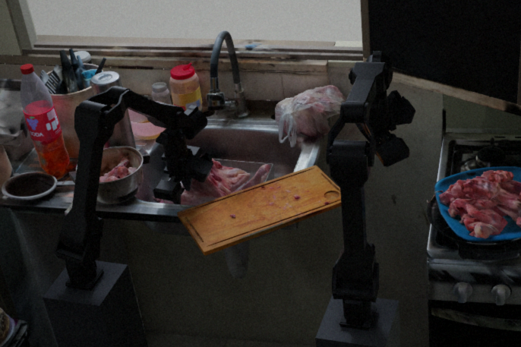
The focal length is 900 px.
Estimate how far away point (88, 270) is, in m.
1.947
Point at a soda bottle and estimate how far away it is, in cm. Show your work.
Pixel: (48, 129)
Edge pixels: (27, 74), (58, 171)
Span in the image = √((58 − 27)² + (171 − 74)²) = 102 px
Real span ≈ 27.3 cm
Depth = focal length × real span ÷ span in the image = 900 × 27.3 ÷ 102 = 240.9 cm
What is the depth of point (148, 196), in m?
2.403
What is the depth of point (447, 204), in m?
1.995
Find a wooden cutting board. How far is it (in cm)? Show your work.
Pixel: (254, 215)
Edge pixels: (190, 234), (335, 184)
Span in the image = √((335 − 190)² + (234 − 184)²) = 153 px
Real span ≈ 37.6 cm
Depth = focal length × real span ÷ span in the image = 900 × 37.6 ÷ 153 = 221.2 cm
